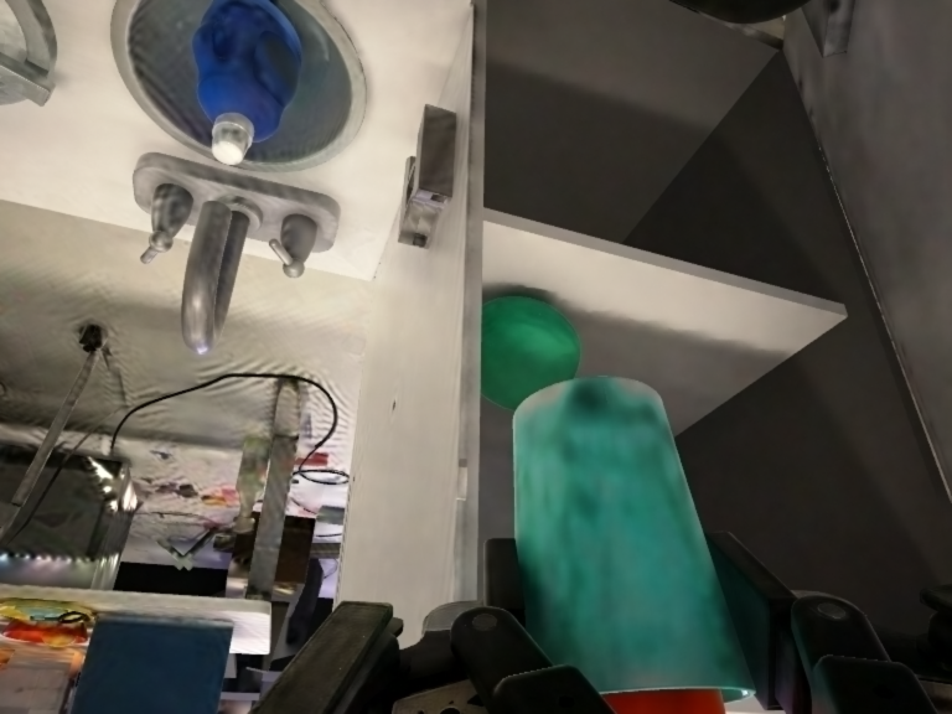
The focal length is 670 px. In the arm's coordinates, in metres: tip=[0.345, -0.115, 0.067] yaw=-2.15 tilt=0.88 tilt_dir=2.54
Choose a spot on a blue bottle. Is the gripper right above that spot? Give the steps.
Blue bottle: pixel (247, 63)
Spot straight below the gripper: (591, 441)
Error right in the image ≈ -0.180 m
Error up in the image ≈ -0.095 m (measured parallel to the ground, though from here the point appears above the landing spot)
Image right, in the arm's axes = (cos(yaw), sin(yaw)) = (cos(-2.15), sin(-2.15)) = (-0.547, -0.837)
Image up, in the arm's axes = (-sin(yaw), cos(yaw)) = (0.837, -0.547)
Move = error right * image right + error up * image up = -0.180 * (-0.547, -0.837) + (-0.095) * (0.837, -0.547) = (0.019, 0.203) m
Target = tip + move = (0.345, -0.115) + (0.019, 0.203) = (0.364, 0.088) m
Length of the move = sqrt(0.019^2 + 0.203^2) = 0.204 m
Lined up (within 0.02 m)? 0.204 >= 0.02, so no
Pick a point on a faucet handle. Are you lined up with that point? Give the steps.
Faucet handle: pixel (300, 232)
Spot straight below the gripper: (591, 441)
Error right in the image ≈ -0.176 m
Error up in the image ≈ -0.235 m (measured parallel to the ground, though from here the point appears above the landing spot)
Image right, in the arm's axes = (cos(yaw), sin(yaw)) = (cos(-2.15), sin(-2.15)) = (-0.547, -0.837)
Image up, in the arm's axes = (-sin(yaw), cos(yaw)) = (0.837, -0.547)
Move = error right * image right + error up * image up = -0.176 * (-0.547, -0.837) + (-0.235) * (0.837, -0.547) = (-0.100, 0.276) m
Target = tip + move = (0.345, -0.115) + (-0.100, 0.276) = (0.245, 0.161) m
Length of the move = sqrt((-0.100)^2 + 0.276^2) = 0.294 m
Lined up (within 0.02 m)? 0.294 >= 0.02, so no
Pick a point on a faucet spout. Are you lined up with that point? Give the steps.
Faucet spout: pixel (213, 277)
Spot straight below the gripper: (591, 441)
Error right in the image ≈ -0.196 m
Error up in the image ≈ -0.158 m (measured parallel to the ground, though from here the point appears above the landing spot)
Image right, in the arm's axes = (cos(yaw), sin(yaw)) = (cos(-2.15), sin(-2.15)) = (-0.547, -0.837)
Image up, in the arm's axes = (-sin(yaw), cos(yaw)) = (0.837, -0.547)
Move = error right * image right + error up * image up = -0.196 * (-0.547, -0.837) + (-0.158) * (0.837, -0.547) = (-0.025, 0.250) m
Target = tip + move = (0.345, -0.115) + (-0.025, 0.250) = (0.320, 0.135) m
Length of the move = sqrt((-0.025)^2 + 0.250^2) = 0.251 m
Lined up (within 0.02 m)? 0.251 >= 0.02, so no
